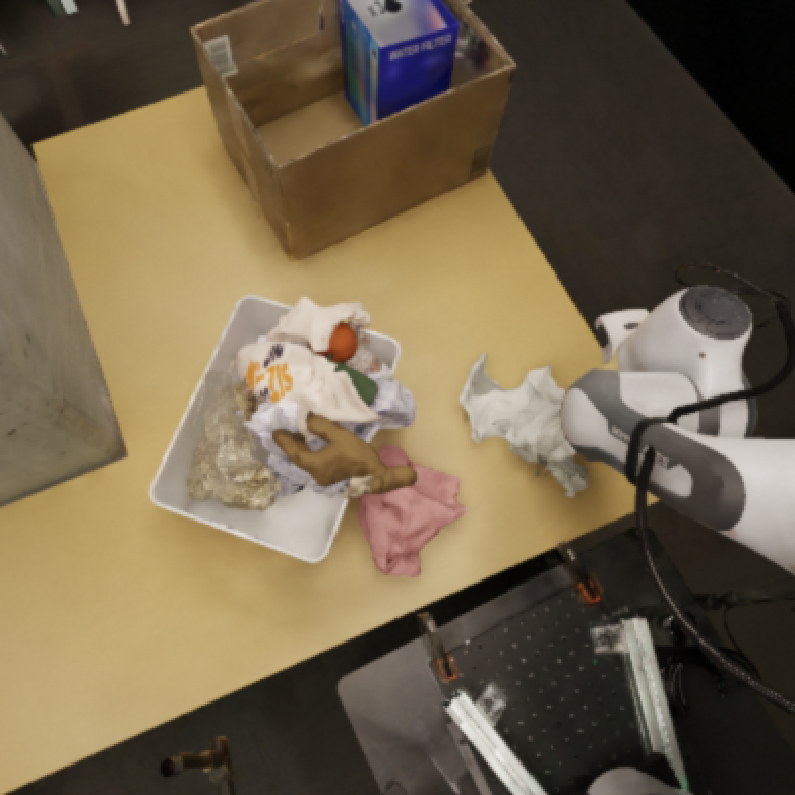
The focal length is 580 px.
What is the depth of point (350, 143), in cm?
96.9
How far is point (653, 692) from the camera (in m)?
0.886
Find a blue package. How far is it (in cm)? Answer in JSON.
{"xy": [397, 11], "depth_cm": 107.6}
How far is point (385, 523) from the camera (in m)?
0.952
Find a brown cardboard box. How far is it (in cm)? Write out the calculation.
Position in the image: (352, 171)
Edges: (228, 152), (492, 34)
Apparent size = sqrt((492 - 228)^2 + (152 - 34)^2) = 289 px
Physical size ≈ 53.4 cm
Depth = focal length * physical size / apparent size = 580 * 53.4 / 289 = 107.2 cm
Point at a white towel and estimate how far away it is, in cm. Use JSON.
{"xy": [531, 427], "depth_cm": 98.9}
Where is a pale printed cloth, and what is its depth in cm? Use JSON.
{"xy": [336, 397], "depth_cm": 87.8}
